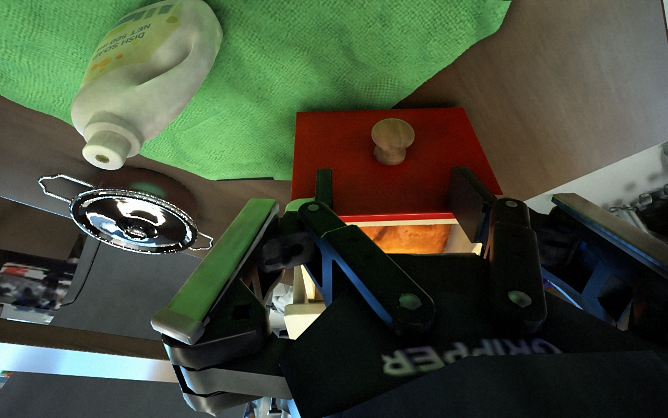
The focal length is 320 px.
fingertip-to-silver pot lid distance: 23.0 centimetres
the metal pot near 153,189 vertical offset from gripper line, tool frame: down 4.6 centimetres
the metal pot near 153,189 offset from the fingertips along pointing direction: 8.2 centimetres
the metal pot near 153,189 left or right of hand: left
